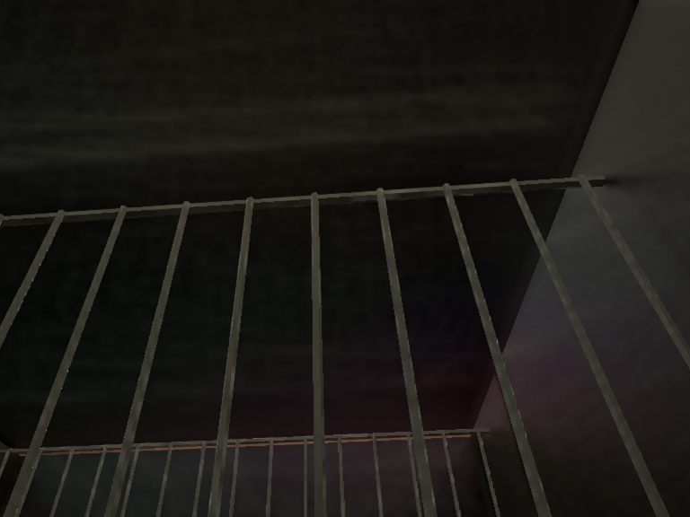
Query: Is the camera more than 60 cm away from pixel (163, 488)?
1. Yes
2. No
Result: 2.
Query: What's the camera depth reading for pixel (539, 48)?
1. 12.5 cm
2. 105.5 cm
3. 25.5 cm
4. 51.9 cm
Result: 3.
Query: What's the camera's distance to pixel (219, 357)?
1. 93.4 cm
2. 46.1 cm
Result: 2.
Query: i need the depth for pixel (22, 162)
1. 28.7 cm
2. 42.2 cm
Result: 1.
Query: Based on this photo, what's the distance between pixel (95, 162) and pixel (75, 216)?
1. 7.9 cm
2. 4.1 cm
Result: 2.
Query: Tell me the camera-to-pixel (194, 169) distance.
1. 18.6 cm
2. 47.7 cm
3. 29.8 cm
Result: 3.
